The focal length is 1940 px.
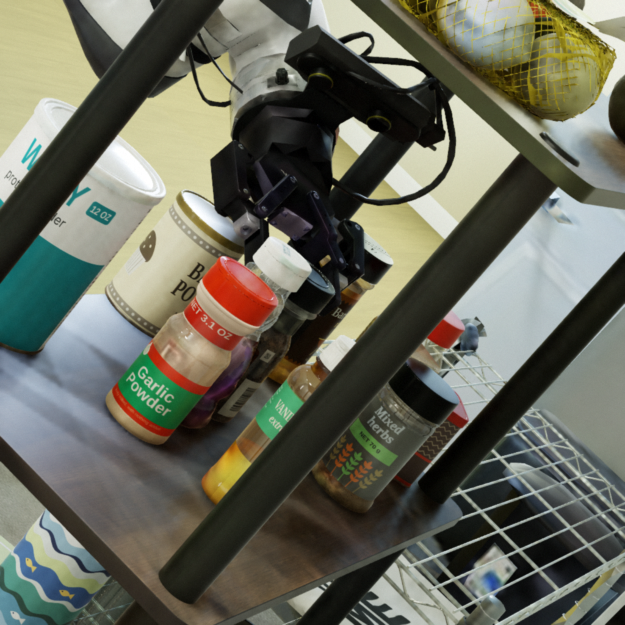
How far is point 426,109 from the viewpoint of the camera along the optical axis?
1.535m

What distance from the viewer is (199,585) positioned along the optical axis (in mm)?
1162

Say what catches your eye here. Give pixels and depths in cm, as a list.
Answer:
- red lidded garlic powder bottle (187,354): 130.6 cm

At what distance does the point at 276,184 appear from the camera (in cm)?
148.6

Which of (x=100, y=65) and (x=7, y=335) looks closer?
(x=7, y=335)

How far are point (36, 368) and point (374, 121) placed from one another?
0.377 meters

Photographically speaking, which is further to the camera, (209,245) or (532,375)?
(532,375)

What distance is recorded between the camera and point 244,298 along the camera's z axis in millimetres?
1293

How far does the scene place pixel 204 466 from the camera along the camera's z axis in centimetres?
137.0

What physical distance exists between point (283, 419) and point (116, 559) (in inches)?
7.53

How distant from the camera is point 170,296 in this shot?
1500 millimetres

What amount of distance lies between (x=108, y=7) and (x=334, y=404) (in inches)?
21.94

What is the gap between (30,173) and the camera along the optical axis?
3.927 feet

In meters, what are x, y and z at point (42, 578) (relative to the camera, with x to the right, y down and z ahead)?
(-0.219, 0.216, 1.579)

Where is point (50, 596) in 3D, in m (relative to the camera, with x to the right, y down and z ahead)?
(-0.213, 0.231, 1.582)

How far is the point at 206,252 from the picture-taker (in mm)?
1489

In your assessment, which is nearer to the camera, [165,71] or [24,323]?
[165,71]

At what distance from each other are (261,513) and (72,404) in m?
0.207
